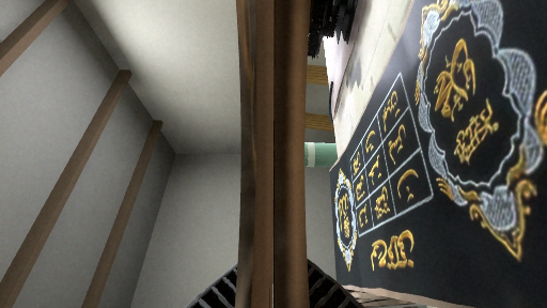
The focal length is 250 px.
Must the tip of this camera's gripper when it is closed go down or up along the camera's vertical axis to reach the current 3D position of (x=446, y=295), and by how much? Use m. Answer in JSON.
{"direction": "down", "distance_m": 0.068}

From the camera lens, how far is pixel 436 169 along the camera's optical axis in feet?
0.683

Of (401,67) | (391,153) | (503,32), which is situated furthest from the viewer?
(391,153)

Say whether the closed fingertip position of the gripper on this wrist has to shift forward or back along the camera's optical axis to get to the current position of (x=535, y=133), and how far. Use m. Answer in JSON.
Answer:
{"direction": "forward", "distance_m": 0.037}

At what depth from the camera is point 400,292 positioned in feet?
0.888

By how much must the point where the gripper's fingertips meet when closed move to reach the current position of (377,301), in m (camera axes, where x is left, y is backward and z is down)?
(-0.153, -0.288, 0.174)

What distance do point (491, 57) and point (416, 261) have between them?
0.185m

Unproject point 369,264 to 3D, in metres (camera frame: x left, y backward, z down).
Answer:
(-0.142, -0.371, 0.164)

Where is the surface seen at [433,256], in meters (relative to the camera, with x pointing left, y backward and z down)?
(-0.135, -0.211, 0.086)

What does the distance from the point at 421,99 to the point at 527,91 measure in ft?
0.379

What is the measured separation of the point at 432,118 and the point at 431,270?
0.130 metres

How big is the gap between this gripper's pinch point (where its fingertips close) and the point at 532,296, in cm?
13.6

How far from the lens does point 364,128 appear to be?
399 mm

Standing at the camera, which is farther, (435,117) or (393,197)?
(393,197)

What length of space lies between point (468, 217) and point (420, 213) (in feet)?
0.208

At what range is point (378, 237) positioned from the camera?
0.334 metres

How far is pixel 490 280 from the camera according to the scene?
151 mm

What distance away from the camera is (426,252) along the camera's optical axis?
221 millimetres

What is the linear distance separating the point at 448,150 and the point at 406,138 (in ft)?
0.231

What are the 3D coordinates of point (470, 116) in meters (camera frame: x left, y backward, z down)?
(-0.129, -0.163, -0.025)

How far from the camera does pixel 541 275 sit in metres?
0.117

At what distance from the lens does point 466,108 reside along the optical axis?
167mm

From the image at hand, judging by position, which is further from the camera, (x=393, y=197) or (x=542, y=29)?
(x=393, y=197)

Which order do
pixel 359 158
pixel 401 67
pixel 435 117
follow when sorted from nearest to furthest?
pixel 435 117, pixel 401 67, pixel 359 158

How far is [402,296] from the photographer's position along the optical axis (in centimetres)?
26.7

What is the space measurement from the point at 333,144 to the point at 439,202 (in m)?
1.319
